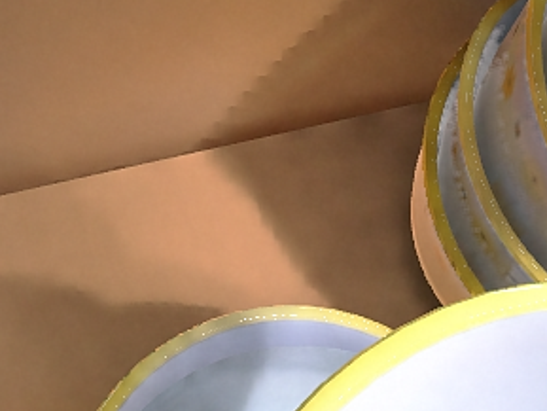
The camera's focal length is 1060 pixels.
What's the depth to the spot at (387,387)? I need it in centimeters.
about 14.1 centimeters

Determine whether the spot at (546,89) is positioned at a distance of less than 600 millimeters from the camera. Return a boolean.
true

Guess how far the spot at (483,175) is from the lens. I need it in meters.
about 0.268 meters

